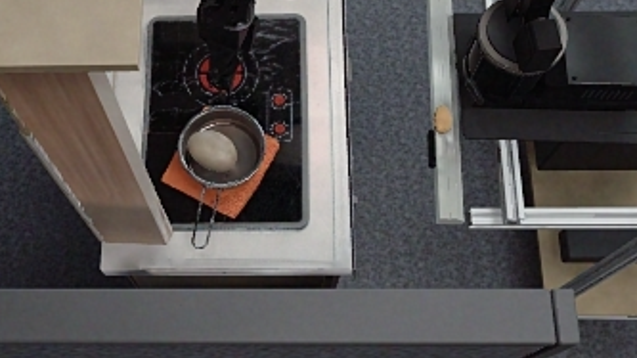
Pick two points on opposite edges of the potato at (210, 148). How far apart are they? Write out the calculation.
True size ≈ 5.6 cm
Edges: (193, 135), (233, 165)
Size in pixels = √((233 − 193)² + (165 − 135)²) = 50 px
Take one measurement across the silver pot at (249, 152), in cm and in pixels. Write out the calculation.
True size ≈ 7.8 cm
Edges: (178, 151), (234, 189)
Size in pixels = √((234 − 178)² + (189 − 151)²) = 68 px
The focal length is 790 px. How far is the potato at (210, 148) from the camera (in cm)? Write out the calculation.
Depth = focal length × true size / size in pixels = 790 × 5.6 / 50 = 88.5 cm
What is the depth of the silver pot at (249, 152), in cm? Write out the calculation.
Depth = focal length × true size / size in pixels = 790 × 7.8 / 68 = 90.6 cm
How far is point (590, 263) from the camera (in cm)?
142.8
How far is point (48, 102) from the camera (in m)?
0.563
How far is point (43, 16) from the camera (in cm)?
49.1
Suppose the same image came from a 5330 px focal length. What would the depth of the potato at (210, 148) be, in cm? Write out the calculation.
Depth = focal length × true size / size in pixels = 5330 × 5.6 / 50 = 597.0 cm
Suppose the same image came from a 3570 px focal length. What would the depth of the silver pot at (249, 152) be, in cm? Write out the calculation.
Depth = focal length × true size / size in pixels = 3570 × 7.8 / 68 = 409.5 cm
